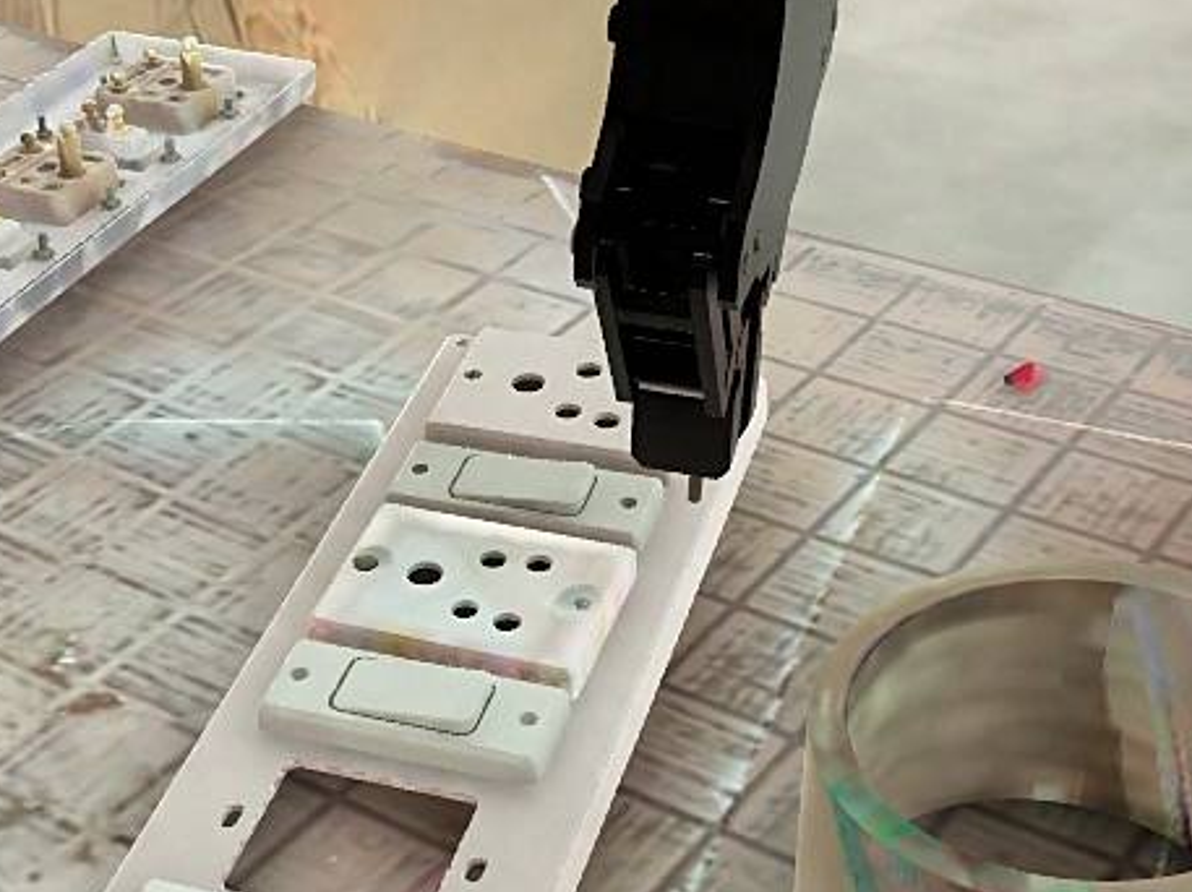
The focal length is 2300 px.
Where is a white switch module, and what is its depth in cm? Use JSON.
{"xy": [363, 702], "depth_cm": 44.2}
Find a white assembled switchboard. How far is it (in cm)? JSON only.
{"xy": [134, 123], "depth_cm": 71.8}
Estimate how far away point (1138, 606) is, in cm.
41.3
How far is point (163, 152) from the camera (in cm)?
70.1
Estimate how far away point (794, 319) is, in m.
0.612
